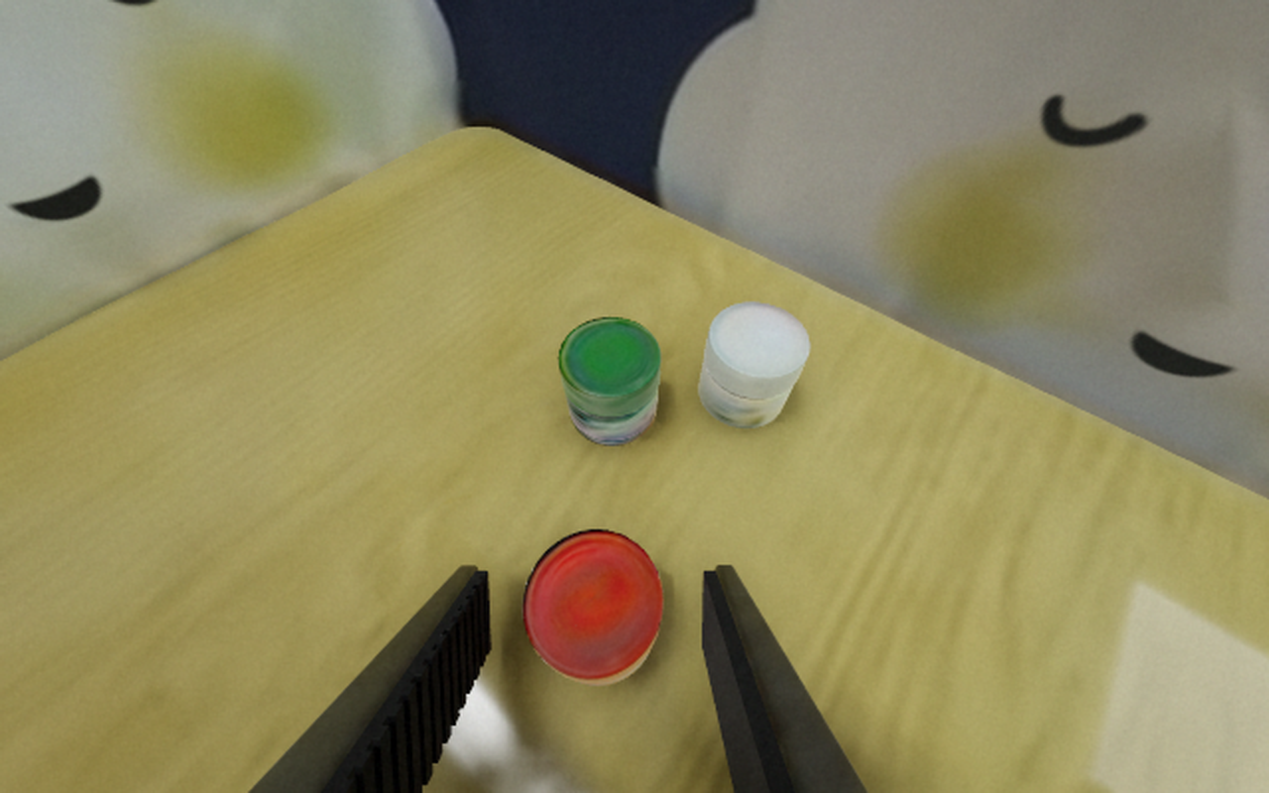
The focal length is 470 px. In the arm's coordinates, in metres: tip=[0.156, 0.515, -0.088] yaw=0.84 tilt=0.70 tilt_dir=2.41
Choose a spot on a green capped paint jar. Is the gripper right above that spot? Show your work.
Green capped paint jar: at (617, 433)
Spot straight below the gripper: (598, 603)
Gap right in the picture: about 0.003 m
Gap up in the picture: about 0.056 m
Picture right, in the arm's axes = (cos(yaw), sin(yaw)) = (cos(0.84), sin(0.84)) = (0.667, 0.745)
Picture up, in the arm's axes = (-sin(yaw), cos(yaw)) = (-0.745, 0.667)
Move = gap right * picture right + gap up * picture up = 0.003 * (0.667, 0.745) + 0.056 * (-0.745, 0.667) = (-0.040, 0.040) m
New position = tip + move = (0.156, 0.515) + (-0.040, 0.040) = (0.116, 0.555) m
Length of the move = sqrt((-0.040)^2 + 0.040^2) = 0.057 m
Lined up (within 0.02 m)? 0.057 >= 0.02, so no
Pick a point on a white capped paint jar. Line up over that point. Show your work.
White capped paint jar: at (736, 407)
Spot straight below the gripper: (598, 603)
Gap right in the picture: about 0.045 m
Gap up in the picture: about 0.066 m
Picture right, in the arm's axes = (cos(yaw), sin(yaw)) = (cos(0.84), sin(0.84)) = (0.667, 0.745)
Picture up, in the arm's axes = (-sin(yaw), cos(yaw)) = (-0.745, 0.667)
Move = gap right * picture right + gap up * picture up = 0.045 * (0.667, 0.745) + 0.066 * (-0.745, 0.667) = (-0.019, 0.078) m
New position = tip + move = (0.156, 0.515) + (-0.019, 0.078) = (0.137, 0.593) m
Length of the move = sqrt((-0.019)^2 + 0.078^2) = 0.080 m
Lined up already (within 0.02 m)? 0.080 >= 0.02, so no
